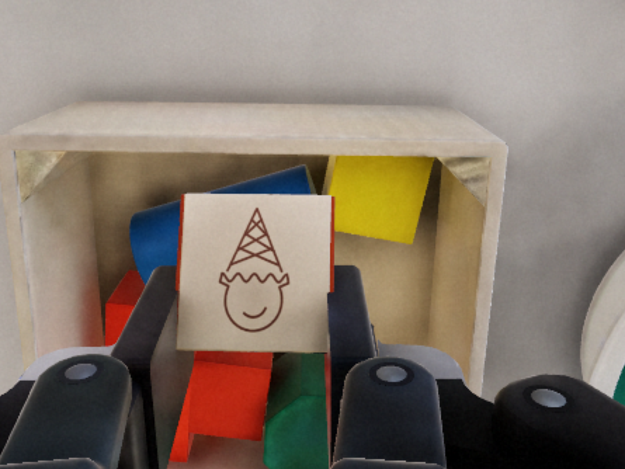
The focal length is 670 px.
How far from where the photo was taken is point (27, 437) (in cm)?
7.3

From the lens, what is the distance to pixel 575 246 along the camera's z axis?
24.6cm

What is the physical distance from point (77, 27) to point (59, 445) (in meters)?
0.180

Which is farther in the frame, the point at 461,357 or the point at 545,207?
the point at 545,207

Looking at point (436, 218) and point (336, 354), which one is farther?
point (436, 218)

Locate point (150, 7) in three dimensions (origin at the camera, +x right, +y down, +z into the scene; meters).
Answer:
(-0.053, -0.075, 0.217)

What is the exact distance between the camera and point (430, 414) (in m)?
0.078

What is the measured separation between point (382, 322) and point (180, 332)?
0.476ft

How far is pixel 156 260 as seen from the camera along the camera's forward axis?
0.689ft

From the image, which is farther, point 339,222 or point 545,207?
point 545,207

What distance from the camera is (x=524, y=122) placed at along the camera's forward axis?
231 millimetres

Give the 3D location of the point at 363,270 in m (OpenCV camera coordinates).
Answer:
(0.018, 0.013, 0.243)

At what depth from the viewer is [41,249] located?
0.189 m

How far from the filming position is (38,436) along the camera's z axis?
74 mm

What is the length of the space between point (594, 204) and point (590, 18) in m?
0.064

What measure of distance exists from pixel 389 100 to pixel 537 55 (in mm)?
51

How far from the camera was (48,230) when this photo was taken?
19.4 centimetres
